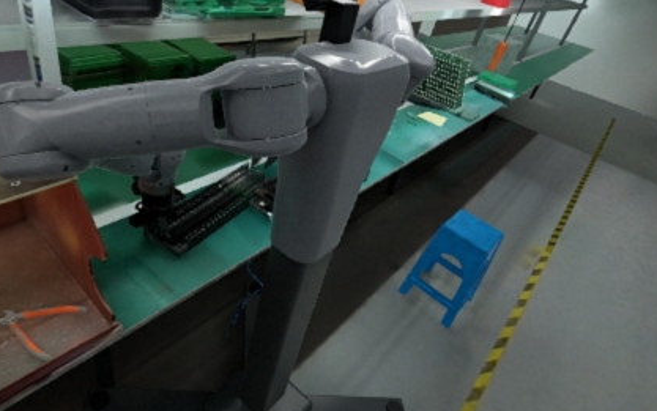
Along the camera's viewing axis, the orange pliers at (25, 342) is twenty-seven inches out.
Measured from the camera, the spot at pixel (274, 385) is forty-five inches away.
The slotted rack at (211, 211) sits forty-two inches from the camera.
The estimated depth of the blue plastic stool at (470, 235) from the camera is seventy-two inches.
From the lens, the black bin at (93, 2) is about twenty-eight inches away.
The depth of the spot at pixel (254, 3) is forty inches.
